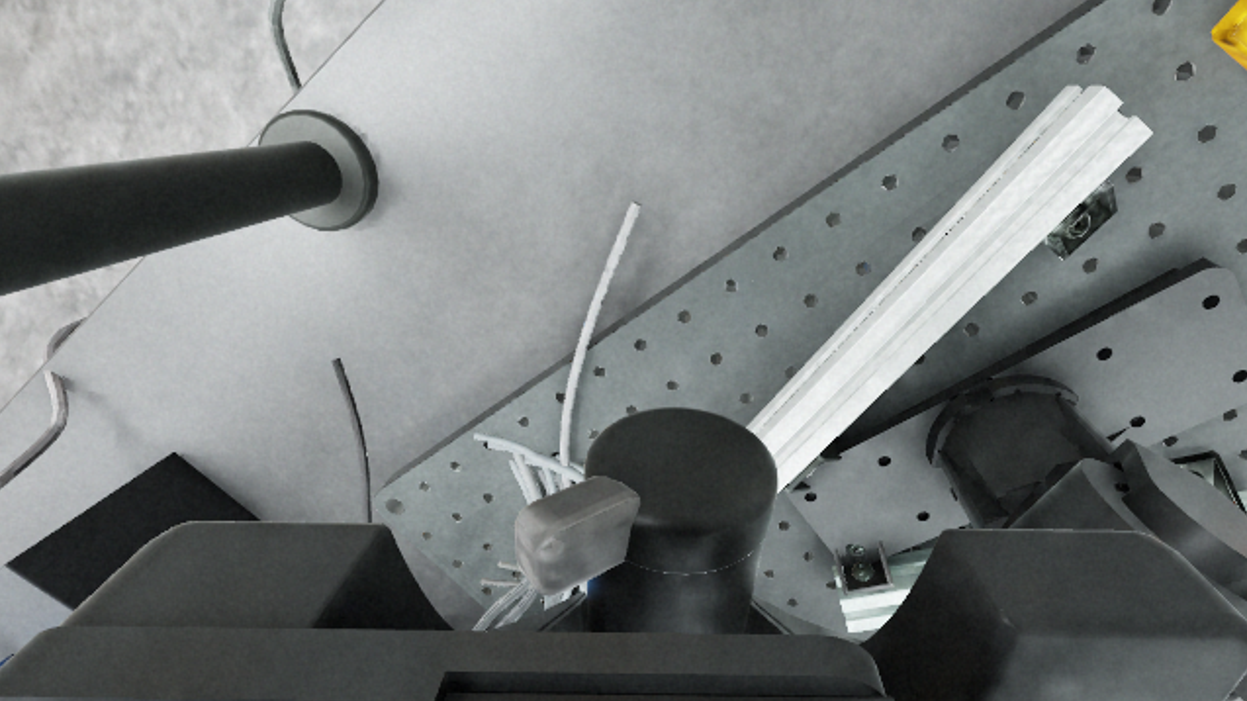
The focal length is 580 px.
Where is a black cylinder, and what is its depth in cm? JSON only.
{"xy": [656, 512], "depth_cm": 10.6}
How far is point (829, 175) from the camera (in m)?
0.249
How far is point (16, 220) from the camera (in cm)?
13.7
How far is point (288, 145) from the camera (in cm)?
23.6
